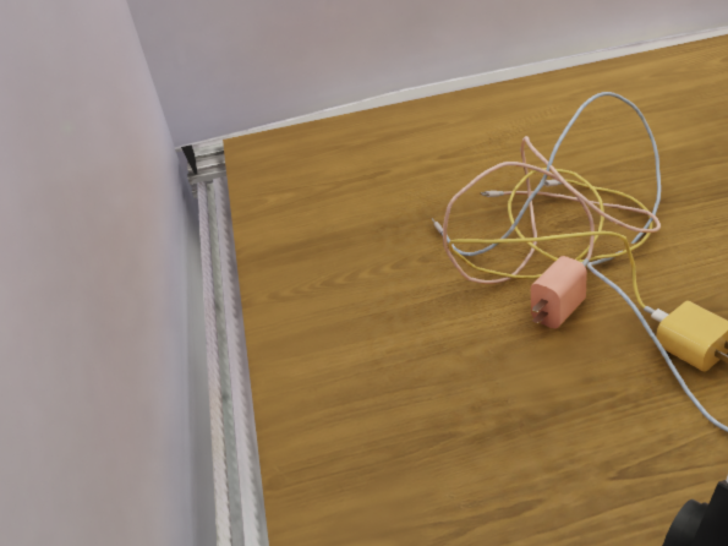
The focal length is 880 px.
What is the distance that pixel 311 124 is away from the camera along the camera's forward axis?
105.9cm

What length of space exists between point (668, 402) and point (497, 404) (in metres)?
0.126

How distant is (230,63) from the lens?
1.030 m

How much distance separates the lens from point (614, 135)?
950mm

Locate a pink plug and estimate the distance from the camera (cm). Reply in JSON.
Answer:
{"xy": [553, 291], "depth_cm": 70.3}

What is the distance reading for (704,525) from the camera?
1.298ft

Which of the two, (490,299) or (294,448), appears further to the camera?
(490,299)

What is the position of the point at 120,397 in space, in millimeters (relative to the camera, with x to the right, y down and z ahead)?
(-153, 78, 555)

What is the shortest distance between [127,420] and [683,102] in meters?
0.722

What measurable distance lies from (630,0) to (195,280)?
2.060 ft

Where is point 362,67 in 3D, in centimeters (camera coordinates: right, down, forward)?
(-0.1, -24.8, 106.4)

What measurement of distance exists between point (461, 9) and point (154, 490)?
0.694 metres

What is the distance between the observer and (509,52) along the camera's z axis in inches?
42.86

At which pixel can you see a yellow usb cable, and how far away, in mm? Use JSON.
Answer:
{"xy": [461, 240], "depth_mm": 692}

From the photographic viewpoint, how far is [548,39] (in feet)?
3.572

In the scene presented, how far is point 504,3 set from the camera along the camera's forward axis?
104.9cm

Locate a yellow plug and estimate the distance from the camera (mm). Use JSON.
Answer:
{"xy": [688, 322], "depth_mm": 675}

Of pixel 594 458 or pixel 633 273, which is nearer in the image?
pixel 594 458

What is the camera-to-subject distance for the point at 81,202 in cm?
56.8

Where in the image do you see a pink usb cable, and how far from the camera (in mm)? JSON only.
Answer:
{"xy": [542, 158], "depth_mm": 738}
